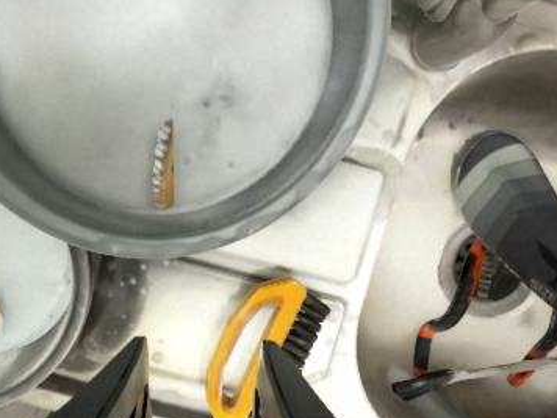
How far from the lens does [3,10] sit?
184mm

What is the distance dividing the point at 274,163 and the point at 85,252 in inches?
4.64

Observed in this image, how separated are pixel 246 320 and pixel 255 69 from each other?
0.520 feet

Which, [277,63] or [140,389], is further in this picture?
[277,63]

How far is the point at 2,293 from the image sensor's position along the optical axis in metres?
0.216

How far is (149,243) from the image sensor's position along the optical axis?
0.575ft

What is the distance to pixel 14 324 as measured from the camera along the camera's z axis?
0.218 meters

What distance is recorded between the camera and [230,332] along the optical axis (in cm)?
24.6

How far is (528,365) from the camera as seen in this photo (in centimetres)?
40.9

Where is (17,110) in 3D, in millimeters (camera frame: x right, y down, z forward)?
(-145, -54, 185)

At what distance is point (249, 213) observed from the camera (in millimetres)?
184

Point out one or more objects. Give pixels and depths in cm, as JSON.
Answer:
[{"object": "large grey pot", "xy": [132, 18], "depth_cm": 19.4}, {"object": "black grey footwear", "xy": [501, 204], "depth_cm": 41.2}, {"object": "orange handled brush", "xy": [280, 293], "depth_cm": 25.2}]

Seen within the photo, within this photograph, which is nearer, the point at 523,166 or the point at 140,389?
the point at 140,389

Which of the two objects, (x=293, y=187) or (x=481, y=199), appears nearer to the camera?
(x=293, y=187)

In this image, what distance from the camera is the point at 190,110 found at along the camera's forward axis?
200 millimetres

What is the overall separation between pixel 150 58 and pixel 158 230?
0.094 m

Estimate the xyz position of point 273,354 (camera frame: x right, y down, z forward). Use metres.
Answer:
(-0.002, 0.036, 0.088)

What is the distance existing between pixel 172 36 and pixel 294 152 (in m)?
0.090
